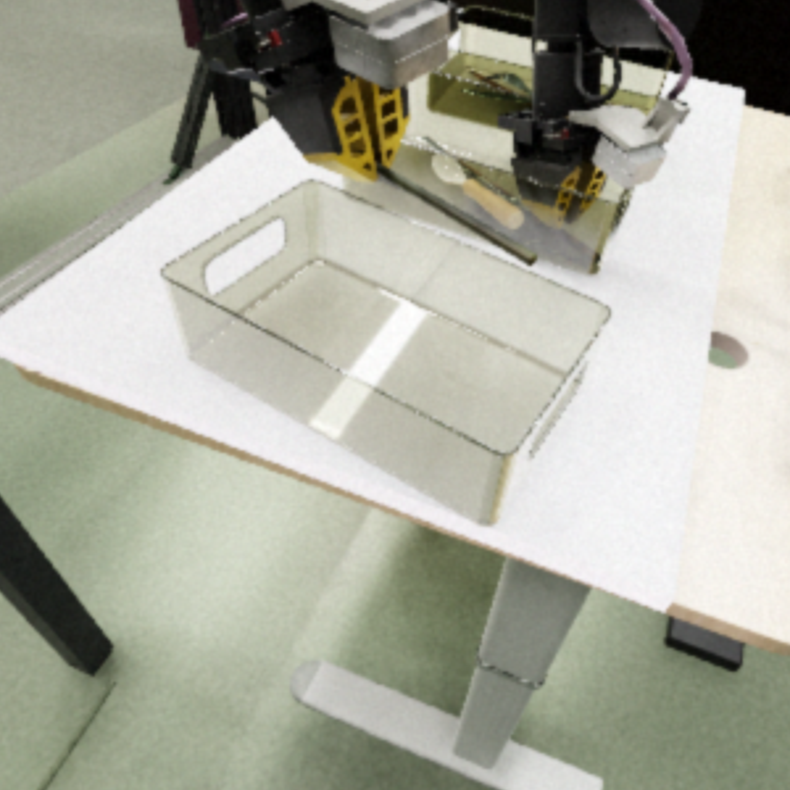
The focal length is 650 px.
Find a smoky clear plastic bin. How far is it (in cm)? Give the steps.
Pixel: (472, 401)
Opposite edges: (220, 231), (561, 426)
Size in the image = √((561 - 220)² + (426 - 231)²) = 393 px
Physical size ≈ 27.4 cm
Distance from the camera = focal length · physical size / size in the image = 650 · 27.4 / 393 = 45.3 cm
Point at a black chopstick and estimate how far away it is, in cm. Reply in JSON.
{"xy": [456, 211], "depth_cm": 35.7}
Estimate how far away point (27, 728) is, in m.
0.837
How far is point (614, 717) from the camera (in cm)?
91.7
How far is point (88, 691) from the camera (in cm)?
87.4
